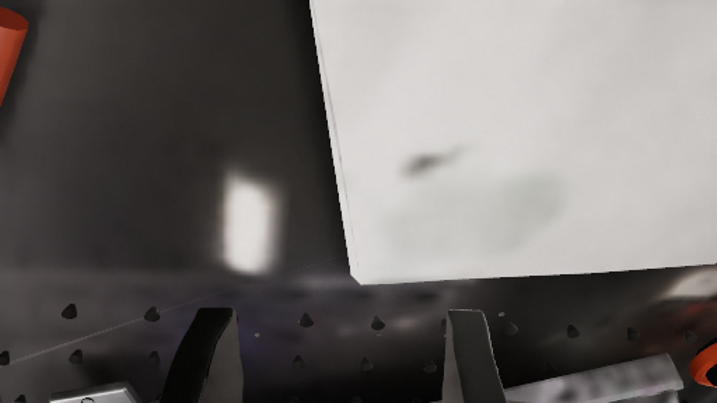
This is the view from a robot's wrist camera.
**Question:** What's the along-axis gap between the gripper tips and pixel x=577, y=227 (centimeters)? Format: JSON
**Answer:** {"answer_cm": 9.3}

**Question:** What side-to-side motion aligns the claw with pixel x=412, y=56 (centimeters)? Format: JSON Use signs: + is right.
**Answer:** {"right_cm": 1.7}

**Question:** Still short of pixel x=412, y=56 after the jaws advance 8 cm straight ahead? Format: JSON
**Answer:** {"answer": false}

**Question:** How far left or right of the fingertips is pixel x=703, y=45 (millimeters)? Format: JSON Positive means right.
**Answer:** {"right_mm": 99}

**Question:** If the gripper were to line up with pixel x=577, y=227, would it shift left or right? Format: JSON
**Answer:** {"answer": "right"}

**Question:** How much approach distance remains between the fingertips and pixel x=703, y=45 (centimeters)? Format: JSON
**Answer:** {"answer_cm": 7.0}

